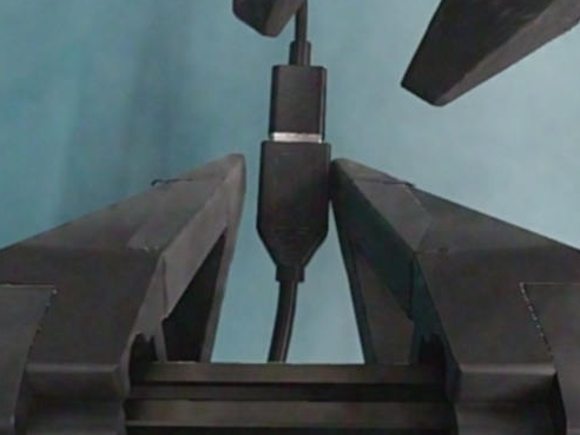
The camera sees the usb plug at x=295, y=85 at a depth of 6.5 inches.
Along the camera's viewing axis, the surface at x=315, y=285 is 8.0 inches out.
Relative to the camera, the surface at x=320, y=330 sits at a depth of 8.0 inches.
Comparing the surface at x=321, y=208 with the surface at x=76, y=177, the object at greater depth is the surface at x=76, y=177.
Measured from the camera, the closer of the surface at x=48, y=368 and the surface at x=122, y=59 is the surface at x=48, y=368.
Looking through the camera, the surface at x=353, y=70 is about 8.8 inches away.
